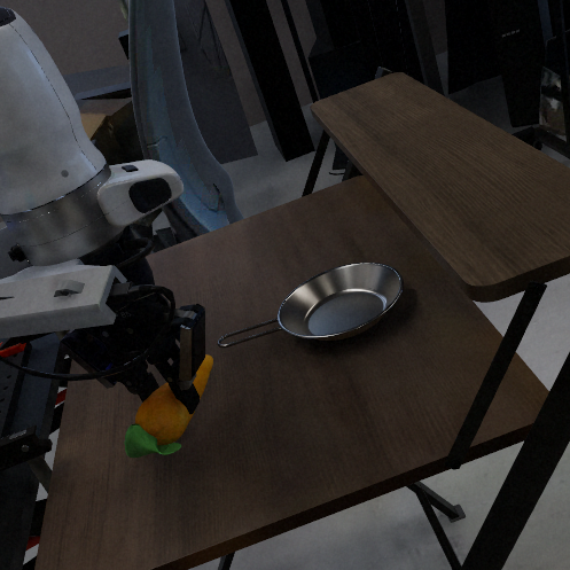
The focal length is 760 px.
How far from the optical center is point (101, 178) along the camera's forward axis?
56.4cm

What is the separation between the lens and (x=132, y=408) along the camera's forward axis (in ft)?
2.58

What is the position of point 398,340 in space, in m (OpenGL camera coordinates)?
(0.111, -0.054, -0.735)

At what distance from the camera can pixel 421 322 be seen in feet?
2.45

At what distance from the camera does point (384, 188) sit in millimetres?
729

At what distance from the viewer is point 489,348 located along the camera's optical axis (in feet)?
2.22

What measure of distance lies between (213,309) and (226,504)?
1.120 ft

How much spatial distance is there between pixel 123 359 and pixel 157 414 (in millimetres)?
55

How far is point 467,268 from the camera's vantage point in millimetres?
549

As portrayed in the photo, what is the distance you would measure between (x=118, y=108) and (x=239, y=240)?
0.76 m

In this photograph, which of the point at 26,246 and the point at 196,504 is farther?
the point at 196,504

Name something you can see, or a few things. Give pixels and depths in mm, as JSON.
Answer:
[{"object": "silver metal pan", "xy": [338, 291], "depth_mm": 846}, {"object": "yellow-orange carrot", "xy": [166, 424], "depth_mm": 644}]

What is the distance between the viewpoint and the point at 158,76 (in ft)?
5.18

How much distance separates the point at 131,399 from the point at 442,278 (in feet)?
1.17

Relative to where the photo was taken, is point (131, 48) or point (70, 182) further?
point (131, 48)

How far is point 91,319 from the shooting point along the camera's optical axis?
507mm

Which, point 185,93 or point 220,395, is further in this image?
point 185,93

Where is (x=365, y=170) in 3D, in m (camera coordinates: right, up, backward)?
(0.084, 0.119, -0.790)
